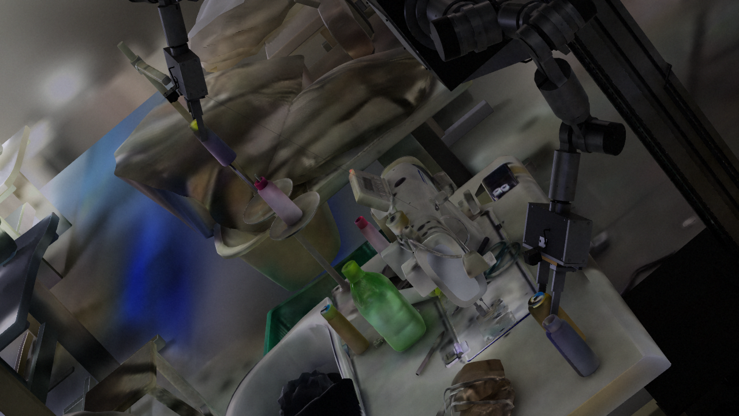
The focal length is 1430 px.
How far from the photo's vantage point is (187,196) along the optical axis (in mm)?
4308

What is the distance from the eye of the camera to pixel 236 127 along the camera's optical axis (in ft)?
13.416

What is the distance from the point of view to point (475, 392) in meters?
2.454

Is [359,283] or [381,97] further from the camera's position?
[381,97]

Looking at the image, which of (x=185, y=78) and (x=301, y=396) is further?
(x=301, y=396)

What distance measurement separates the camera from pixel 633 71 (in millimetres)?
2897

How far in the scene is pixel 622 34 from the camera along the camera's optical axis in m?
2.855

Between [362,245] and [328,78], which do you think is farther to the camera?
[362,245]

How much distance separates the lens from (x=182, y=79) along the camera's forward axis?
2826 mm

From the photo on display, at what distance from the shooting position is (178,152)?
14.157 ft

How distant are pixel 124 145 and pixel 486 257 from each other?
226.6cm

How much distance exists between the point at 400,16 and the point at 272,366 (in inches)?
40.54

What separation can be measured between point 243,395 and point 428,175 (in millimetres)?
689

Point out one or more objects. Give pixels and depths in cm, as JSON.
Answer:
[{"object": "purple-grey cylinder", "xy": [559, 337], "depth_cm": 233.3}, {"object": "green plastic bottle", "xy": [411, 327], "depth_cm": 284.4}, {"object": "thread stand", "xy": [259, 208], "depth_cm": 306.2}, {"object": "pink spool", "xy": [284, 212], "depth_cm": 289.8}]

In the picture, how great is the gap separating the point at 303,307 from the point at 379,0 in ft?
6.451

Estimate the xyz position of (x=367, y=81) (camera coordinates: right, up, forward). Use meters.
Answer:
(-0.006, 0.344, 3.907)

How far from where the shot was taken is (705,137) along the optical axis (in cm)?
295.8

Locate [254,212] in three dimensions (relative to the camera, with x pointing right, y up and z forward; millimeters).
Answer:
(-246, -10, 3063)
